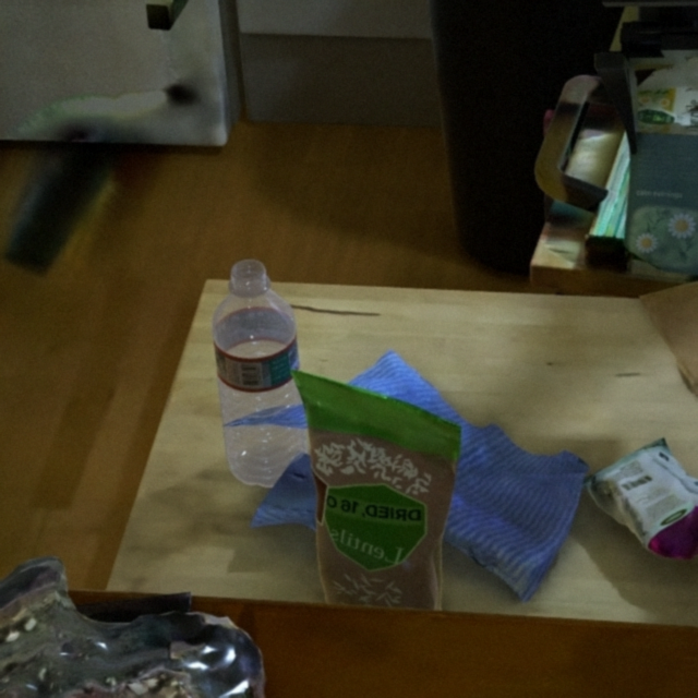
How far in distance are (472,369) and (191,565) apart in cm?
31.4

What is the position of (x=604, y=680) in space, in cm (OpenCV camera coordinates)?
(16.1, 20.9, 151.9)

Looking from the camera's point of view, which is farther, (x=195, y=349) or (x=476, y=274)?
(x=476, y=274)

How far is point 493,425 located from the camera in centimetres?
193.3

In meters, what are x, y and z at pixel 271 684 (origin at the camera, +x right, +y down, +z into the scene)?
(-0.050, 0.213, 1.533)

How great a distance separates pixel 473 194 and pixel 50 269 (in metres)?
0.657

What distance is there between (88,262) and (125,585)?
6.088 ft

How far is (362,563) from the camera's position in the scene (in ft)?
5.656

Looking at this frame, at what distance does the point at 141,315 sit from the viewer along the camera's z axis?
353.8cm

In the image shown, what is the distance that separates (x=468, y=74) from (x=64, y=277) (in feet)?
2.332

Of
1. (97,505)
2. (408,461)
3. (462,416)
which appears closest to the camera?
(408,461)

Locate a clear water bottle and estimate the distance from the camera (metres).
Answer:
[255, 357], 1.816 metres

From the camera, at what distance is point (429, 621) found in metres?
1.569

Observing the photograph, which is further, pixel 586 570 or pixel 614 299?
pixel 614 299

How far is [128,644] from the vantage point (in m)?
1.487

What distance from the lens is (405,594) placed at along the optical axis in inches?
67.75

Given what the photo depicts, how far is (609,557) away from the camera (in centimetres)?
182.3

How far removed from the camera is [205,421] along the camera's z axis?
6.480 ft
